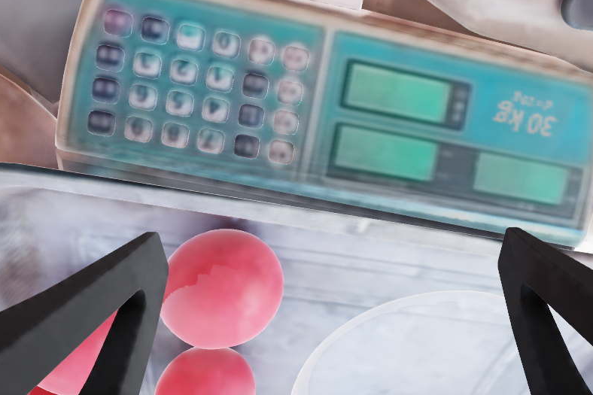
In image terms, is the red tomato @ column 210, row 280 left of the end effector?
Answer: yes
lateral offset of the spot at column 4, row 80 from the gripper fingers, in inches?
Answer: Just about 8.1 in left.
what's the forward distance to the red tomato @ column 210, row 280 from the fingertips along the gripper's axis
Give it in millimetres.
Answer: The red tomato @ column 210, row 280: 43 mm.
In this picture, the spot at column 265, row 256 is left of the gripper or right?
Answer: left
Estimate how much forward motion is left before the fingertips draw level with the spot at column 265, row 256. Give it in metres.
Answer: I'd say 0.060 m.
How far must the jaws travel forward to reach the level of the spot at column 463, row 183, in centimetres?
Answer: Around 11.6 cm forward.
